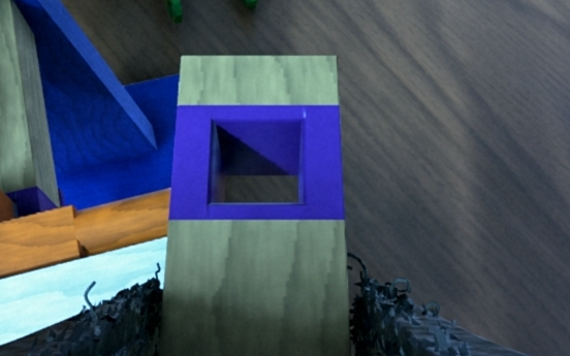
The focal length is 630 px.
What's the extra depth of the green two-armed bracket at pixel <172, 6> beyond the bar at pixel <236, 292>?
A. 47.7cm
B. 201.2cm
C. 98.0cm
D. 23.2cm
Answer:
D. 23.2cm
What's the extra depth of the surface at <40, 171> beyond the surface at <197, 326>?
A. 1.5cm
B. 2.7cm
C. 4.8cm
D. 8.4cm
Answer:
D. 8.4cm
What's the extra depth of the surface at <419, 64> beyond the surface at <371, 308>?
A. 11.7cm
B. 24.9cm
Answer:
B. 24.9cm
